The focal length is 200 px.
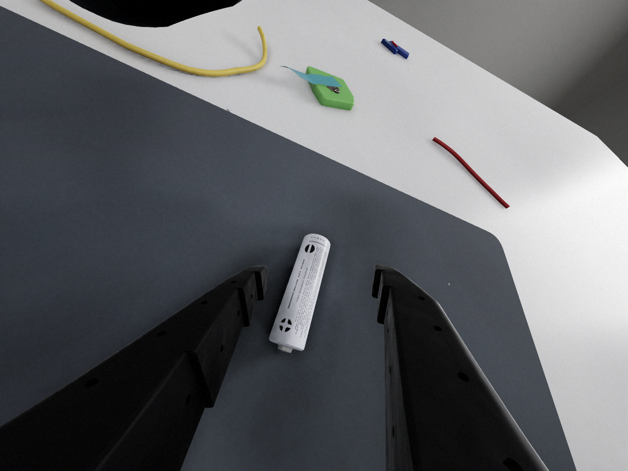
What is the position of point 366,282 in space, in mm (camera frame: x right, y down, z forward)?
(29, 26, 108)

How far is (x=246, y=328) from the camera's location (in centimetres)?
8.0

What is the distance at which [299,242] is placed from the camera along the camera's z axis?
0.348ft

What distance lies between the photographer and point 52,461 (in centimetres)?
2.1

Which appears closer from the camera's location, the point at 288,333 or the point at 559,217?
the point at 288,333

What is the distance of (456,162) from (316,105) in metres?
0.162

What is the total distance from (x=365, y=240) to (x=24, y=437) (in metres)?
0.120

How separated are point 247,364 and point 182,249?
5.5 centimetres

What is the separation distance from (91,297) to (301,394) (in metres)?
0.085

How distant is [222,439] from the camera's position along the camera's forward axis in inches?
2.52

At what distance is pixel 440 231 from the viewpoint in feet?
0.488

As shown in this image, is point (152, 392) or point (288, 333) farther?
point (288, 333)

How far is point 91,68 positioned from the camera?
115 millimetres

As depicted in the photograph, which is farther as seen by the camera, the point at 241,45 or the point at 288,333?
the point at 241,45

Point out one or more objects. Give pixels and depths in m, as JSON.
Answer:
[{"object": "green block", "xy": [333, 91], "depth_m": 0.182}, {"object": "red cable", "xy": [503, 202], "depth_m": 0.199}, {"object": "white battery", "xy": [303, 272], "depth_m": 0.084}]

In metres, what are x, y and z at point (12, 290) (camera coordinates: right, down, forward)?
(-0.099, 0.018, 0.064)

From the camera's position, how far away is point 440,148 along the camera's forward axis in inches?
8.55

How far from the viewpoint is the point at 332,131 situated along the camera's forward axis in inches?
6.55
